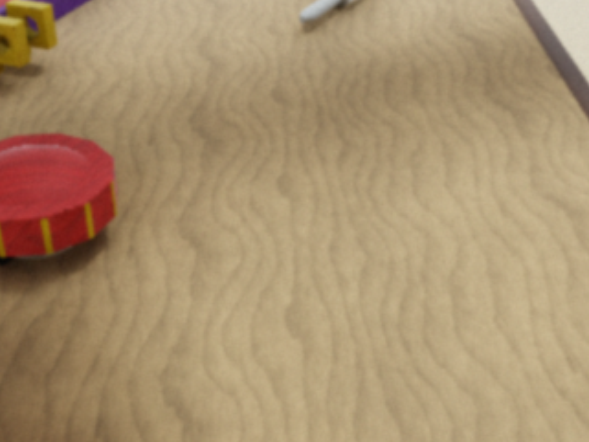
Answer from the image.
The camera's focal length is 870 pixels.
nearest pick (the red cap at (x=10, y=176), point (x=399, y=411)) ... Point (x=399, y=411)
nearest pick (point (x=175, y=48), point (x=540, y=0)) ... Point (x=175, y=48)
nearest pick (point (x=472, y=298), point (x=544, y=417)) ... Point (x=544, y=417)
depth at point (x=305, y=395) ... 19.3 cm
distance from camera to point (x=375, y=376) ... 19.8 cm
